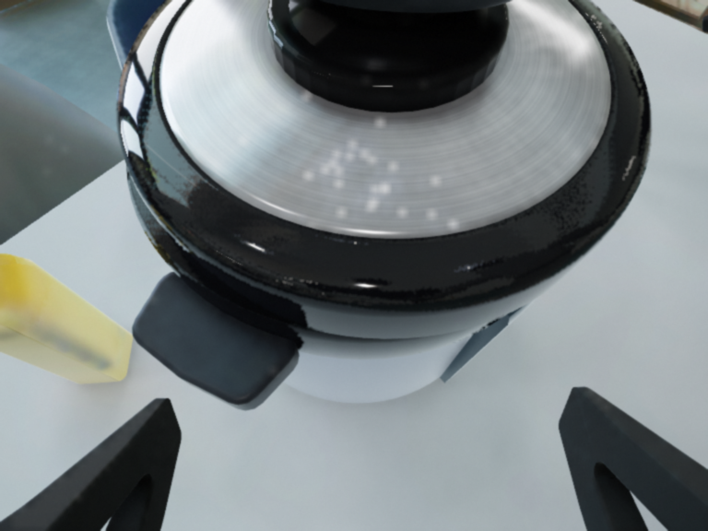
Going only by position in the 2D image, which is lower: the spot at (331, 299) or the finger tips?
In the 2D image, the finger tips appear lower than the spot at (331, 299).
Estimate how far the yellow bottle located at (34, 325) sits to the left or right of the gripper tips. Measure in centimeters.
Approximately 19.7 cm left.
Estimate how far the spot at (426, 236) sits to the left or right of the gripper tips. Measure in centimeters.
Approximately 2.2 cm right.
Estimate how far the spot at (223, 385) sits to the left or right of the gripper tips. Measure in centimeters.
Approximately 5.9 cm left.
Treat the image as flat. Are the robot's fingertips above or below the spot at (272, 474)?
The robot's fingertips appear above the spot at (272, 474) in the image.
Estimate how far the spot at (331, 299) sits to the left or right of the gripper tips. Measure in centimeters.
Approximately 1.1 cm left.
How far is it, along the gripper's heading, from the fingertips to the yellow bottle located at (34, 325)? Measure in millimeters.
134 mm.
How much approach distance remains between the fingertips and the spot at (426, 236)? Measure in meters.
0.069 m or so.
